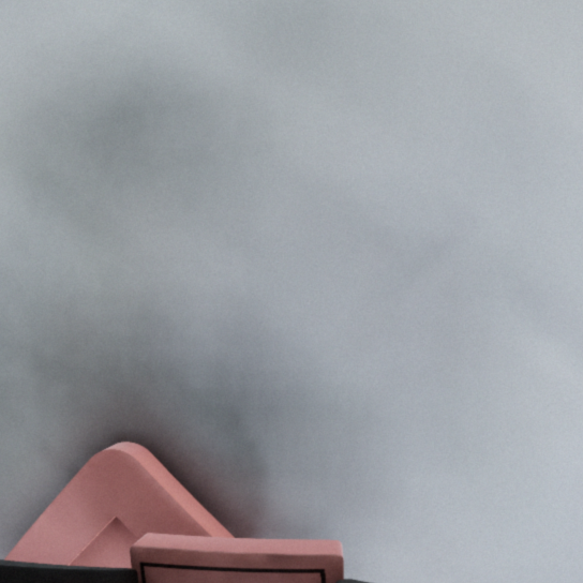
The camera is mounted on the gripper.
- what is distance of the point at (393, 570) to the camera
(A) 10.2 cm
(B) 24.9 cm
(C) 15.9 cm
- (A)
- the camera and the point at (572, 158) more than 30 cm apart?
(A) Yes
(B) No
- (B)
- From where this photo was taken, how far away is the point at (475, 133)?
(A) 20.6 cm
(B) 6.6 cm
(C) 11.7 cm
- (C)
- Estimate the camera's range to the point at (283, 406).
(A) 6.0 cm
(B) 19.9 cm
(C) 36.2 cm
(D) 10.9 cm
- (D)
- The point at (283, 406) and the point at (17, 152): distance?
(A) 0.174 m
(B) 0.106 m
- (B)
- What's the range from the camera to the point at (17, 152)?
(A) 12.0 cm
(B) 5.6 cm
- (A)
